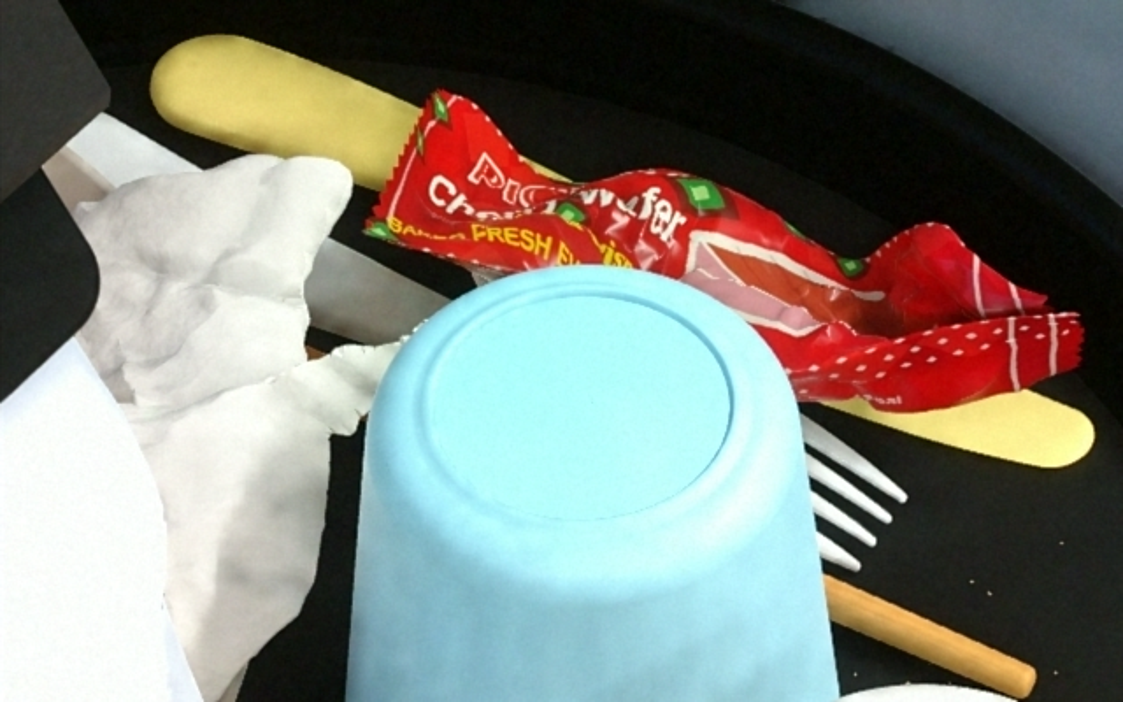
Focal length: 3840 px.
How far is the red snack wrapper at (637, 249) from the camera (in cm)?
59.3
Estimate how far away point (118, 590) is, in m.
0.196
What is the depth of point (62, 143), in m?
0.189
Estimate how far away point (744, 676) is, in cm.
51.4
